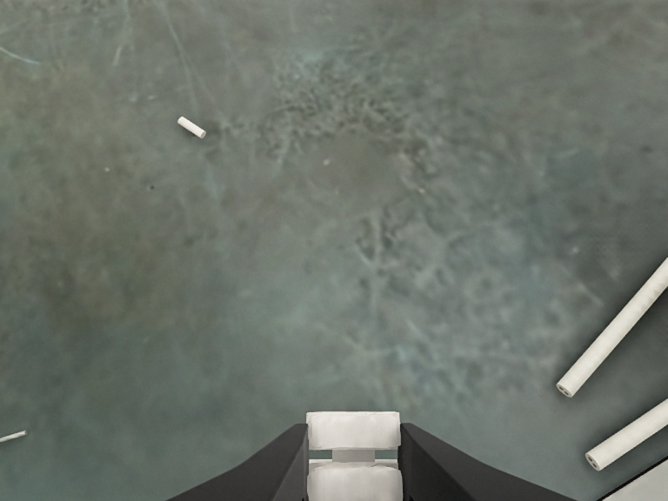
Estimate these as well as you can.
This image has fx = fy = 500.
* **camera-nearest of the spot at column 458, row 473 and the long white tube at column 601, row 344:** The spot at column 458, row 473.
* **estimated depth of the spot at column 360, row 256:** 0.182m.
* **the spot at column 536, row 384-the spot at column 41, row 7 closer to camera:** The spot at column 536, row 384.
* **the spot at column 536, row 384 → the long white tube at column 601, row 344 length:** 0.025m.
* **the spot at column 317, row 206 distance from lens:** 0.188m.
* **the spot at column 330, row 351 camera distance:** 0.171m.
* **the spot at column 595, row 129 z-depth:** 0.197m.
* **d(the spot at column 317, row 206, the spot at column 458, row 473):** 0.136m.
